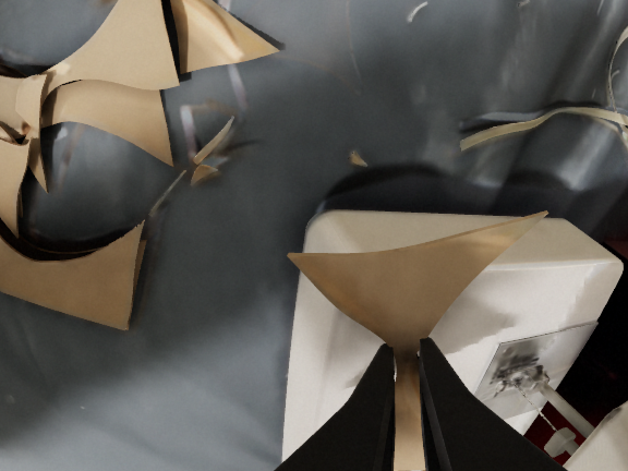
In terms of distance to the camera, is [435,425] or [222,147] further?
[222,147]

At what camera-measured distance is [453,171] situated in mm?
204

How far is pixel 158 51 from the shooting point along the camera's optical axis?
140 millimetres

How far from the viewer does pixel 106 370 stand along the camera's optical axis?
22.8cm

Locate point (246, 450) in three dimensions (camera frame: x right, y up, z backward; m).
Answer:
(-0.060, -0.169, -0.298)

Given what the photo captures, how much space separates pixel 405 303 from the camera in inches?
3.77

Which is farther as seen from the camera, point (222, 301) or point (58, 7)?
point (222, 301)

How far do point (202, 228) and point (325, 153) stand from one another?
0.224 ft

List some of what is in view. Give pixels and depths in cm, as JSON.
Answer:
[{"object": "tan offcut", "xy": [127, 28], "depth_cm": 13.1}, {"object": "bow shaped offcut", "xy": [417, 273], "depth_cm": 9.1}, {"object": "large offcut", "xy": [92, 286], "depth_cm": 18.3}, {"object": "triangle offcut", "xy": [213, 29], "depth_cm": 14.7}]

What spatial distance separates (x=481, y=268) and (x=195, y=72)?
0.436 feet

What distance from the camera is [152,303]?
21.0 centimetres

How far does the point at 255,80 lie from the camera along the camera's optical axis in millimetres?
163

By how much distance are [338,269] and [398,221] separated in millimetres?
99

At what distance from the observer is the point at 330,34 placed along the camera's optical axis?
6.20 inches

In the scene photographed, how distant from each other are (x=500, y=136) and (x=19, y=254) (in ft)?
0.825

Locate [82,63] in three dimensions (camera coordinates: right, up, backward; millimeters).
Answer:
(-94, 62, -135)

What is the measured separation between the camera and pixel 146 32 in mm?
133

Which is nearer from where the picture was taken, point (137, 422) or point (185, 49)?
point (185, 49)
